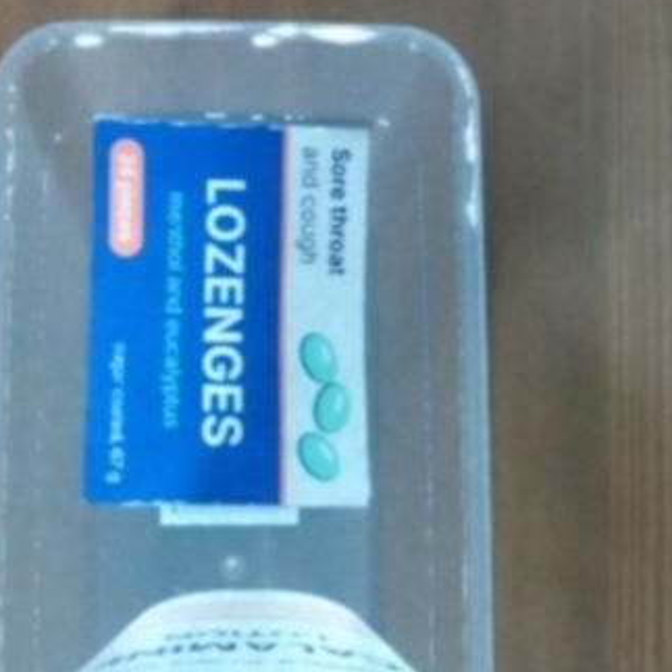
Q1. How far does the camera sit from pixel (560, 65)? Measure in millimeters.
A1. 333mm.

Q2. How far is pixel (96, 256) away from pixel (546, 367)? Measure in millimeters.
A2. 190mm.

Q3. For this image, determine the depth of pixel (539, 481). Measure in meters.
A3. 0.290m.

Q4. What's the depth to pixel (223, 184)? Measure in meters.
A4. 0.207m.

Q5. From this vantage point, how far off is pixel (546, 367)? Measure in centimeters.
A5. 30.1cm.

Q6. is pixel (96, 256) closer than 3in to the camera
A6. No.

